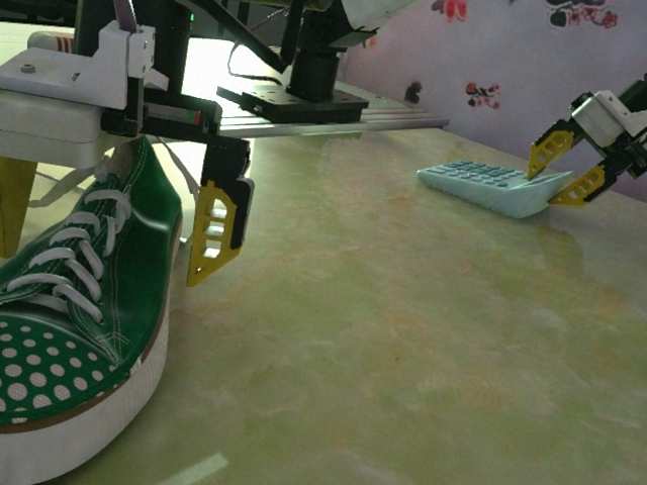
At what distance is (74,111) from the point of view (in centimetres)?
24.4

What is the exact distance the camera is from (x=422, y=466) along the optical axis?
0.923 feet

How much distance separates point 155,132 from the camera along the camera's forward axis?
0.31m

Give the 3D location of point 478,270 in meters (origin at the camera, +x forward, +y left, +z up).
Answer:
(0.503, -0.122, -0.022)

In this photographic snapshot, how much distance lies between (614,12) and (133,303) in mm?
865

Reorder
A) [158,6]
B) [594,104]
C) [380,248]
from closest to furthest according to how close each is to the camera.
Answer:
[158,6], [380,248], [594,104]

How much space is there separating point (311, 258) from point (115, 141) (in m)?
0.16

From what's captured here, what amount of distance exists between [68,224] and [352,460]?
0.17 m

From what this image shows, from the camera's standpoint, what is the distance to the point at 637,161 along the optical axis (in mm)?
627

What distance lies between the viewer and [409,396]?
0.33 meters

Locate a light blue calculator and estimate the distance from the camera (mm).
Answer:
[506,184], 657 mm

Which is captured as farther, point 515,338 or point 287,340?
point 515,338

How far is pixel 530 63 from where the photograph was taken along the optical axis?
3.293 ft

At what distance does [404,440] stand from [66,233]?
0.607 ft

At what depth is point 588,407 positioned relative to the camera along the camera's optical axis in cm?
35.2

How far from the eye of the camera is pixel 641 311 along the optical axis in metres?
0.49

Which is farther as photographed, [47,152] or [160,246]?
[160,246]

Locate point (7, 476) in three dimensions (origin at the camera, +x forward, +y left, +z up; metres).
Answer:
(0.217, 0.107, -0.080)
